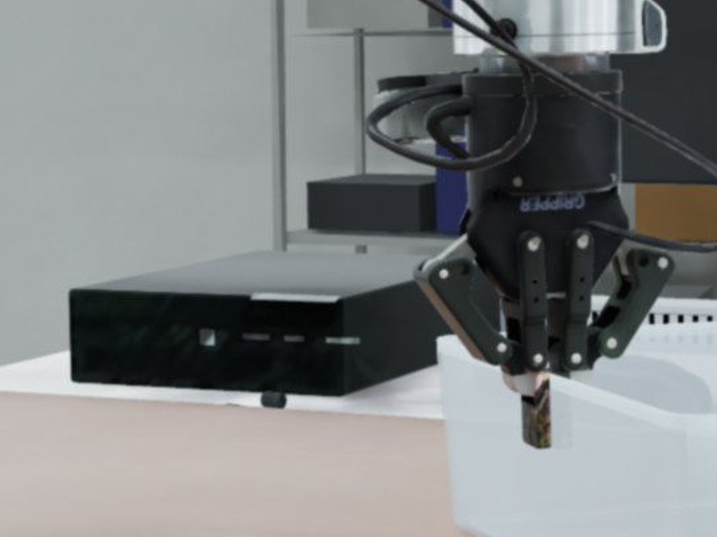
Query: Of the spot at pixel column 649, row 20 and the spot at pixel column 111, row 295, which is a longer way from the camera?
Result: the spot at pixel column 111, row 295
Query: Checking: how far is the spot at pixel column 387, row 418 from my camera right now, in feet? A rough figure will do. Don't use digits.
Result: six feet
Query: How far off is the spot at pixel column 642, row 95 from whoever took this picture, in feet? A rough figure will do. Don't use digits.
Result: eight feet
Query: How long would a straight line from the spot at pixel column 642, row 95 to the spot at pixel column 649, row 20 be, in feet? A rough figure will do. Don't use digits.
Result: four feet
